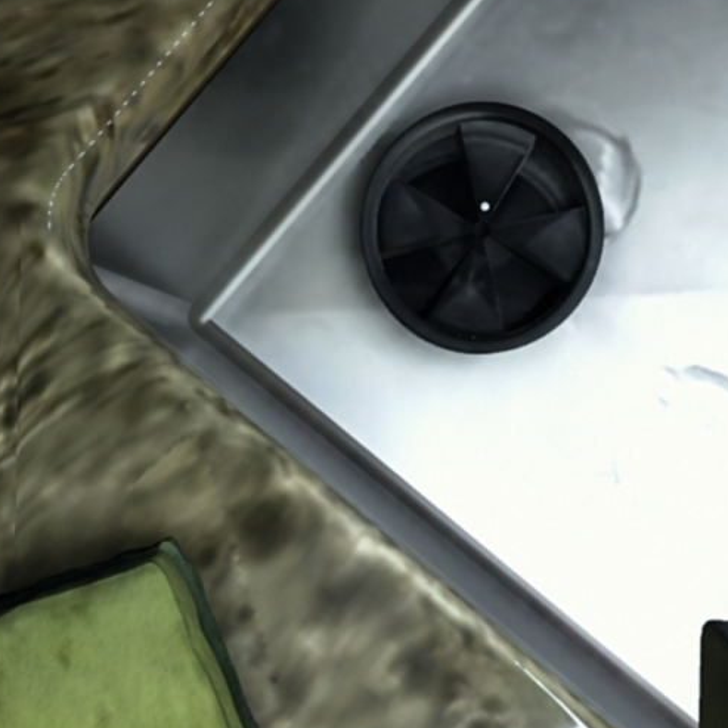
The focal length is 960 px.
**Question:** In the gripper's own coordinates, how far up or down is the black sink stopper located at (x=560, y=192) from its approach axis in cm? Tell me briefly.
**Answer:** Should be 10.8 centimetres up.

**Question:** Would you say pixel (x=657, y=685) is less than 30 centimetres from the gripper's fingertips?
**Answer:** yes

**Question:** How far forward is the black sink stopper located at (x=560, y=192), measured from the fingertips along where the gripper points in cm? Tell me briefly.
**Answer:** Estimated 22.6 centimetres.

**Question:** To point directly at pixel (x=356, y=155), which way does the arm need to shift in the wrist camera view, upward or downward? Tell me briefly.
**Answer:** Up, in the camera frame.

**Question:** If the gripper moves 10 centimetres in the direction it points, is it still short of pixel (x=356, y=155), or not?
**Answer:** yes

